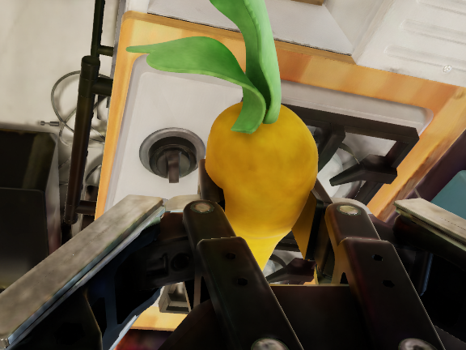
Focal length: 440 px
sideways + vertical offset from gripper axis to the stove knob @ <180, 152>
27 mm to the left, 43 mm down
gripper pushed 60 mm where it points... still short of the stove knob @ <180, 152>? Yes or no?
yes
